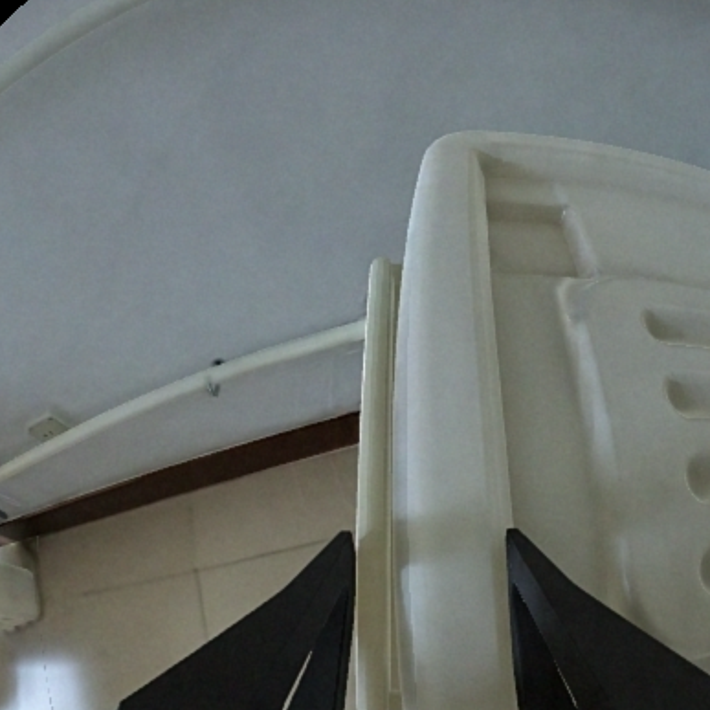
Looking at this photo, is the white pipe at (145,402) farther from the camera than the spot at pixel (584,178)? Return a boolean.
true
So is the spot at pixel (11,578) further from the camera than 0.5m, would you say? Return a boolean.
true
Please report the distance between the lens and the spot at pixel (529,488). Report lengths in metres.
0.109
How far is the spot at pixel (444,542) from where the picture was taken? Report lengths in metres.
0.093
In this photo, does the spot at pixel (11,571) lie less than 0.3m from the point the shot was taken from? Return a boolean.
false
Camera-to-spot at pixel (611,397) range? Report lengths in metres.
0.113
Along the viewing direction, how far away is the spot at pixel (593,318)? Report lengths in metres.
0.131
